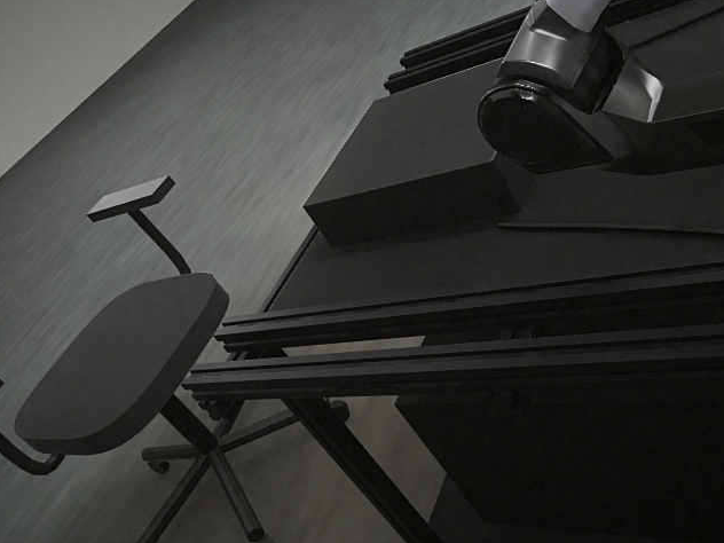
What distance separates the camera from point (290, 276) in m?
0.970

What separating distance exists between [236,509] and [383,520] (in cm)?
33.8

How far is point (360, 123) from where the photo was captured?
3.352ft

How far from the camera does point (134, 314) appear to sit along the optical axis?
1817 mm

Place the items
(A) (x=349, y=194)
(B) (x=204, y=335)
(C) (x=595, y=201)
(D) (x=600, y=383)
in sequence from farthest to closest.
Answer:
1. (B) (x=204, y=335)
2. (A) (x=349, y=194)
3. (C) (x=595, y=201)
4. (D) (x=600, y=383)

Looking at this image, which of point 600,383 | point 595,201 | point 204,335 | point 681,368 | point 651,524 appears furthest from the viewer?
point 204,335

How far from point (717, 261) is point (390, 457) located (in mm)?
1249

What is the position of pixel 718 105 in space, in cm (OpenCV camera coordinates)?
(20.3, -9.4, 43.9)

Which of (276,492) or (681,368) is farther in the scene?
(276,492)

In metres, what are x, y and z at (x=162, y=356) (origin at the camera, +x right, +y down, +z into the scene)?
(-0.408, 0.174, 1.579)

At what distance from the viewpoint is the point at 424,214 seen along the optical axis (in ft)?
2.781

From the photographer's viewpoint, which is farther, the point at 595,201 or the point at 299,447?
the point at 299,447

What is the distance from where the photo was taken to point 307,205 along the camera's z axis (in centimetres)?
91.4

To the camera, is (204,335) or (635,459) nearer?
(635,459)

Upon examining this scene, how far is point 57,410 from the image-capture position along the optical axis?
1.648 m

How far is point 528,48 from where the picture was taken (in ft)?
1.481

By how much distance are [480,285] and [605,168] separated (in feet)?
0.697

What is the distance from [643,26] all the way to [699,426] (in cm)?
49.0

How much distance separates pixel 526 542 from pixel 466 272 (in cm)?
51.3

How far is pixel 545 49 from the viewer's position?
44.8cm

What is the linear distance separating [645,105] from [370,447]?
1.412m

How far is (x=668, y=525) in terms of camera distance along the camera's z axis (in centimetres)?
95.5

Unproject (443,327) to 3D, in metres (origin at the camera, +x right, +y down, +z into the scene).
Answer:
(0.076, 0.051, 0.713)
